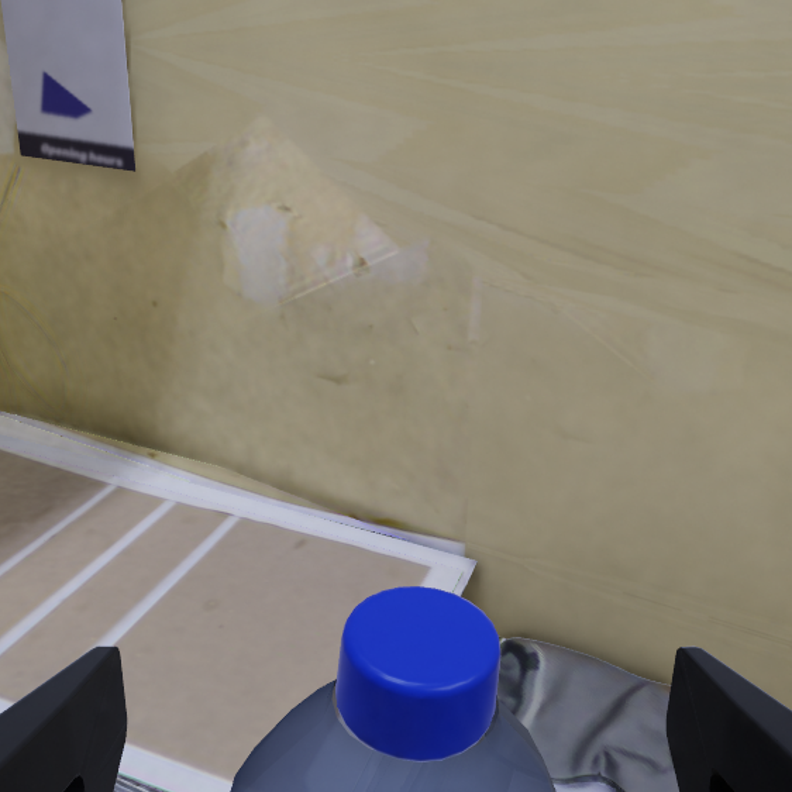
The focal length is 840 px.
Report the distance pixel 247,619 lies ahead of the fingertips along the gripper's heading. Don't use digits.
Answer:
Thirty-one centimetres
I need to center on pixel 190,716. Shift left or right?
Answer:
Left
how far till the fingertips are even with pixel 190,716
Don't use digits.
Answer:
Twenty-four centimetres
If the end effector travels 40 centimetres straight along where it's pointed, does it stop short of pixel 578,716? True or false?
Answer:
False
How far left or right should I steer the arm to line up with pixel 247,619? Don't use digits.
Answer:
Nine centimetres to the left
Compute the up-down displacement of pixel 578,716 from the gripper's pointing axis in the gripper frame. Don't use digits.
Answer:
Twenty-nine centimetres down
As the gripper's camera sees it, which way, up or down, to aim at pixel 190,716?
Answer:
Down
